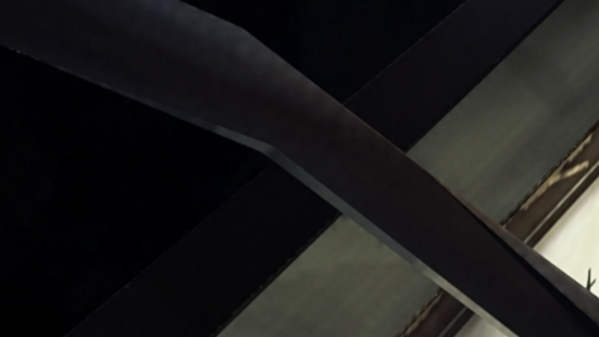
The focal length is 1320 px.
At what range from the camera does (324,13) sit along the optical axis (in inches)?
21.36

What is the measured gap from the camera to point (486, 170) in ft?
0.42

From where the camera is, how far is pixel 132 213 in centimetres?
46.9

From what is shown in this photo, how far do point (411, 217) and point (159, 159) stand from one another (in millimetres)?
454

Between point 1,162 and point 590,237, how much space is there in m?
0.30

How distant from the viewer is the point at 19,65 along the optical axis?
1.330 feet

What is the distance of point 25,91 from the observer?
41.1cm

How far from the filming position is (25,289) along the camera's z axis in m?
0.43

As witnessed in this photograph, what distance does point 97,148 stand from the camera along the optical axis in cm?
44.5

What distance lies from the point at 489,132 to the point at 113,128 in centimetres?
32.8

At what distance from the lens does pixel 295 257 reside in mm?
119

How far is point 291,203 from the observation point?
194 millimetres

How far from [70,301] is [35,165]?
5.6cm

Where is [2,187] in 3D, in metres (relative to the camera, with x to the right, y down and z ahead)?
(-0.094, 0.006, 0.412)

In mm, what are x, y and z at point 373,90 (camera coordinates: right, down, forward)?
(12, -13, 220)

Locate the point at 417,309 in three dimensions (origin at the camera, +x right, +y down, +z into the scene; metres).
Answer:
(0.010, 0.012, 0.111)
